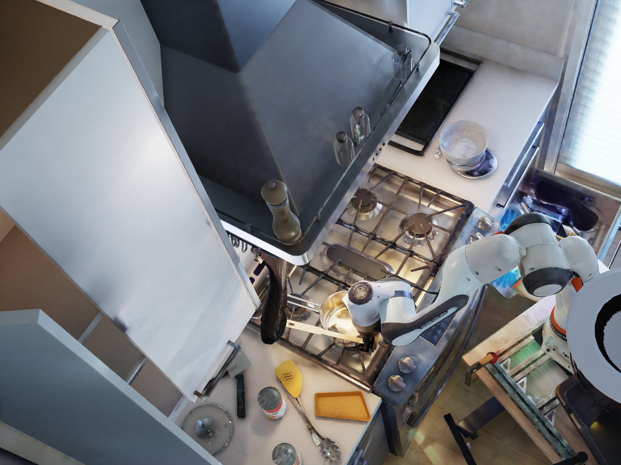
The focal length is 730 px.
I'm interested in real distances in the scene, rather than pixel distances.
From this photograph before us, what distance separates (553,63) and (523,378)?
4.102ft

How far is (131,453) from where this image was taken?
4.759 ft

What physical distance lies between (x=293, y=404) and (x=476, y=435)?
108.2cm

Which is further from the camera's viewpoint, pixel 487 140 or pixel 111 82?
pixel 487 140

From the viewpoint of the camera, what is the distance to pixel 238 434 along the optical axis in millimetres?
2362

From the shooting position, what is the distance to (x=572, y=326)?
28.35 inches

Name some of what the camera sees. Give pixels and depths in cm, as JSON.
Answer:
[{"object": "pepper mill", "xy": [270, 190], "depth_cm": 157.7}, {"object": "cabinet panel", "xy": [138, 235], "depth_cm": 137.8}, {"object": "glass bottle", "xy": [402, 71], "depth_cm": 192.0}]

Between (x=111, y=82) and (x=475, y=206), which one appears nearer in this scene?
(x=111, y=82)

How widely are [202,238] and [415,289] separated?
1149mm

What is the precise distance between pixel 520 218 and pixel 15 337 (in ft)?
4.251

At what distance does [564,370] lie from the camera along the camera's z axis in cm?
228.5

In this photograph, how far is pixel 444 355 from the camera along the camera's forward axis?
253.3cm

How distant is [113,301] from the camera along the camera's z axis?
1.394 meters

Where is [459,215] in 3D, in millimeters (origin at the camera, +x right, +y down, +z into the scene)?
(544, -61, 2658)

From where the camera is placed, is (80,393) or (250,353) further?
(250,353)

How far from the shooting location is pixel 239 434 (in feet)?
7.749

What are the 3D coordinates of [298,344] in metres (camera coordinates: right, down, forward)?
(-0.043, 0.383, 2.490)

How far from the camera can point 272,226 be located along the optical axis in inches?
67.66
